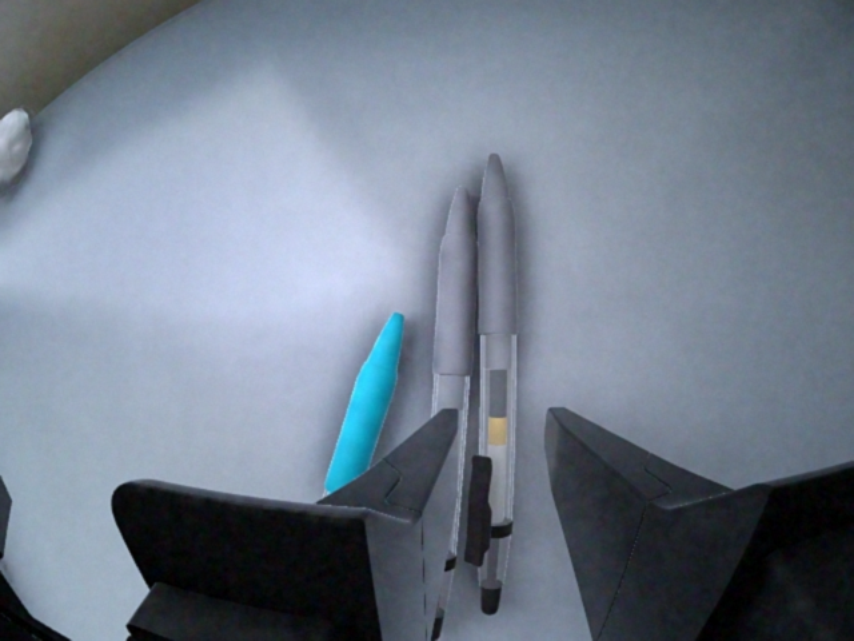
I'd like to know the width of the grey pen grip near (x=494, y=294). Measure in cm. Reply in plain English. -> The grey pen grip near (x=494, y=294): about 1.1 cm.
